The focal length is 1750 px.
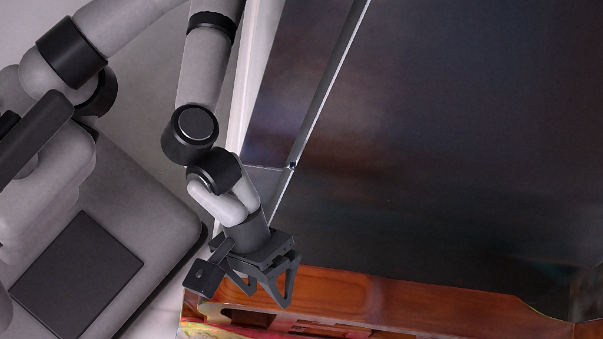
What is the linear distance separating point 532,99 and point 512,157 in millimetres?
279

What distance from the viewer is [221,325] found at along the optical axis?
2888 millimetres

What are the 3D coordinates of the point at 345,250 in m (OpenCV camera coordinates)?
(0.077, 0.142, 3.064)

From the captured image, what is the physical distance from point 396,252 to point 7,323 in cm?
79.6

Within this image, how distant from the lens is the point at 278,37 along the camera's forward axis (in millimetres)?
1918

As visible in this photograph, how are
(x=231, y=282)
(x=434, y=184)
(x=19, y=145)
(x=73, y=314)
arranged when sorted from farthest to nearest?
(x=73, y=314) → (x=231, y=282) → (x=434, y=184) → (x=19, y=145)

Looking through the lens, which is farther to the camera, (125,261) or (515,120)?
(125,261)

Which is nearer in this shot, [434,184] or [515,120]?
[515,120]

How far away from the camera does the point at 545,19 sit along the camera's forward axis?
1.739 m

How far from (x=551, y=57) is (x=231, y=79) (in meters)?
1.603

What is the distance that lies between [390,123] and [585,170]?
0.287m

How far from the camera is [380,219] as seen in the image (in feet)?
9.100

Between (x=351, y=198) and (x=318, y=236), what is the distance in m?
0.337

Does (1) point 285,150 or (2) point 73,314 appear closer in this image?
(1) point 285,150

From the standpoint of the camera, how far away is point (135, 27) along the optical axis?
238.5 cm

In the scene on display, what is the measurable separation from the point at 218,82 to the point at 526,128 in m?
0.404

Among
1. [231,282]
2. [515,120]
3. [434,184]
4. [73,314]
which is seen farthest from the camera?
[73,314]

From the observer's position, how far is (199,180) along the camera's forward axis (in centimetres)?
221.3

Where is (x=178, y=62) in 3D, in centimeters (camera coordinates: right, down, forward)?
(-23.9, -20.8, 340.0)

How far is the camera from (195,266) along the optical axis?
222.7 centimetres

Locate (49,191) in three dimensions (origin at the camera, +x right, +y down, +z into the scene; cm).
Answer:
(-35.3, 3.1, 244.4)

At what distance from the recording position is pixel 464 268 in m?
3.087

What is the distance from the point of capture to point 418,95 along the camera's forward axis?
205.7cm
